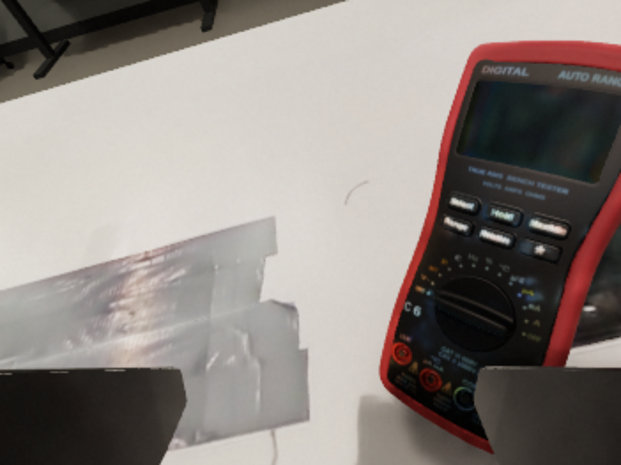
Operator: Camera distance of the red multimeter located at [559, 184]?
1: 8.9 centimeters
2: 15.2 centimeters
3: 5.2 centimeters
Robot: 2
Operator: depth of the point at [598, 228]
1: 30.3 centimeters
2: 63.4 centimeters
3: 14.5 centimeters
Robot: 3
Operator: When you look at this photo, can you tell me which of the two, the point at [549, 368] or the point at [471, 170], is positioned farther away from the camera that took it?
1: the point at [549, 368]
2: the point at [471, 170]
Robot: 2
